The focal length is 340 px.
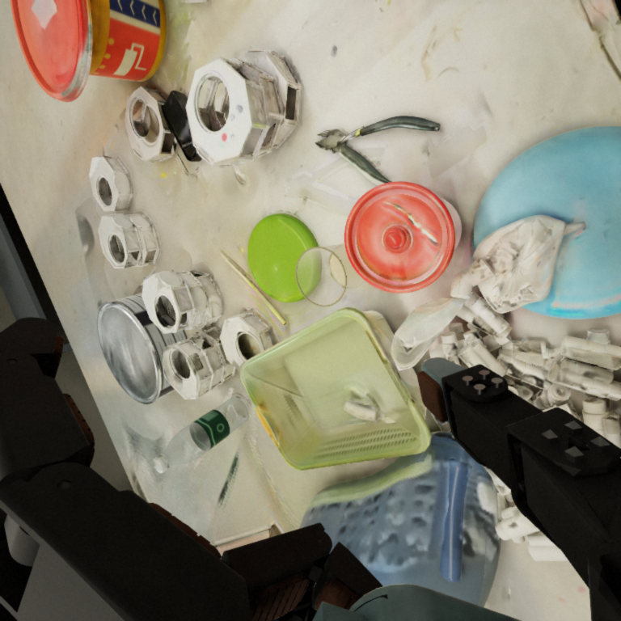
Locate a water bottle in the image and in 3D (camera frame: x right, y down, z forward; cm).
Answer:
(213, 428), at (-19.6, 23.9, 69.4)

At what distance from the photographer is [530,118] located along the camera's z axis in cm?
34.8

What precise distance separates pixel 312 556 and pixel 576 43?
0.455 m

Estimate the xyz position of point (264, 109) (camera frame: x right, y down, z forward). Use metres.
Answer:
(-0.059, -0.255, 0.438)

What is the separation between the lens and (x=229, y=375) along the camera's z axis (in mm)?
754

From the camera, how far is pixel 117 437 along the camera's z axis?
132.9 centimetres

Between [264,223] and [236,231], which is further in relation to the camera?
[236,231]

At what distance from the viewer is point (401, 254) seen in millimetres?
367

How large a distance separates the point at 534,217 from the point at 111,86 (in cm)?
83.5

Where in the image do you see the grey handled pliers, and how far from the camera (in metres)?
(336, 145), 0.465 metres

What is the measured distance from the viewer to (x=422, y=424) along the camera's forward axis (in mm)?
420

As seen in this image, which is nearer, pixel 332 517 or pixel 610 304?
pixel 610 304

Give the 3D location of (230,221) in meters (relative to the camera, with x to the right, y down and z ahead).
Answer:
(-0.147, -0.165, 0.636)

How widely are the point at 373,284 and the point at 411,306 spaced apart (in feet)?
0.387

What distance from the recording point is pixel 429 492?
1.459 feet

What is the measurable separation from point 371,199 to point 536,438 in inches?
11.99

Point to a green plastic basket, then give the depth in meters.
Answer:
[341, 365], 0.580 meters

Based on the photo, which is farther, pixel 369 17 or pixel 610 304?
pixel 369 17

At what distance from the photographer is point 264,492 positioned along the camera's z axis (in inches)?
33.06

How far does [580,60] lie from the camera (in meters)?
0.316
